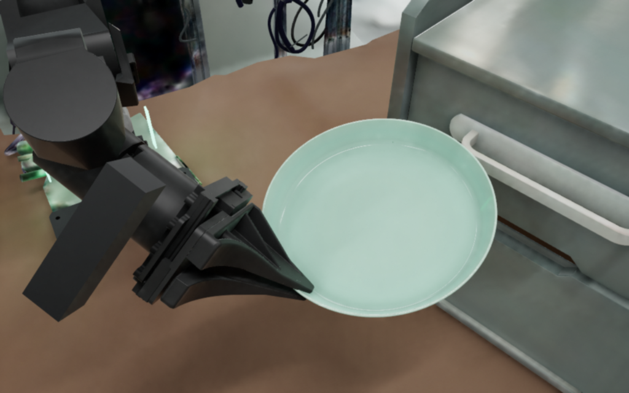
Input: Please report the distance between the lens and the mint green plate at [347, 224]. (Unit: cm)
Output: 46.3 cm
Input: Which of the point at [340, 240] and the point at [69, 93] is the camera farther from?
Output: the point at [340, 240]
Input: Looking at this photo, what's the depth of the point at [592, 347] in cm?
Output: 56.0 cm
Input: Please compute the straight-line distance between the point at [340, 240] and the point at [592, 347]. (Unit: cm)
Output: 29.9 cm
Input: How far does the point at [574, 47] lie from the point of view of this shot in cm?
Output: 49.9 cm
Input: Which one's nearer, the point at [32, 73] or the point at [577, 284]?
Output: the point at [32, 73]
Input: Work out how far the point at [46, 197] is from the camera's viewpoint. (Unit: cm)
Output: 81.2 cm
Input: what's the real distance the point at [574, 47] to the mint green plate at [347, 224]
(Unit: cm)
Output: 25.9 cm
